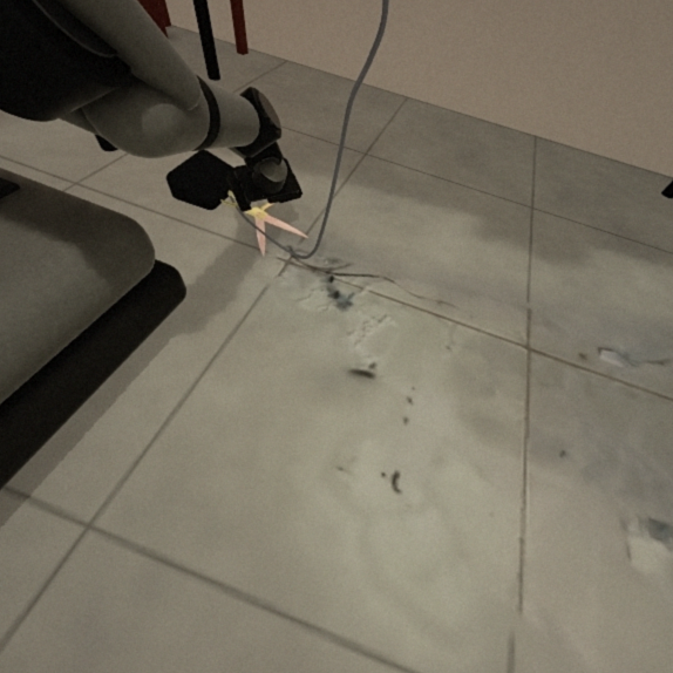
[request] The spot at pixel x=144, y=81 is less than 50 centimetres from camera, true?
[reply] yes
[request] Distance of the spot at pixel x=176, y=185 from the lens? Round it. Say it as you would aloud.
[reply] sixty-eight centimetres
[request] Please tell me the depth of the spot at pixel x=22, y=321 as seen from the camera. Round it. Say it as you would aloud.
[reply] thirty-two centimetres
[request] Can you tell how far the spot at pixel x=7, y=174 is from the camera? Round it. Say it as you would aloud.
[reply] forty-one centimetres
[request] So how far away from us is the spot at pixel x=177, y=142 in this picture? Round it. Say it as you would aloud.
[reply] twenty-six centimetres
